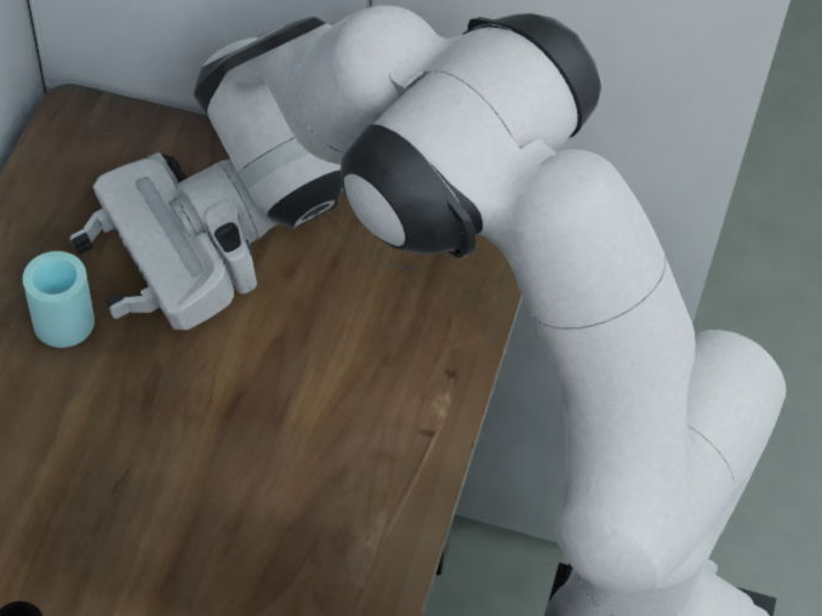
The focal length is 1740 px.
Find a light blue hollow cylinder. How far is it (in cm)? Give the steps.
Pixel: (58, 295)
Edge pixels: (49, 252), (68, 346)
Span in pixels = √((68 - 49)² + (346 - 252)²) = 96 px
Real span ≈ 10.0 cm
Depth = focal length × real span / span in pixels = 1740 × 10.0 / 96 = 181.2 cm
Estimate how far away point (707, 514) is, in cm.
137.7
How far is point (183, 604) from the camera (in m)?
1.622
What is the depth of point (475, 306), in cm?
181.0
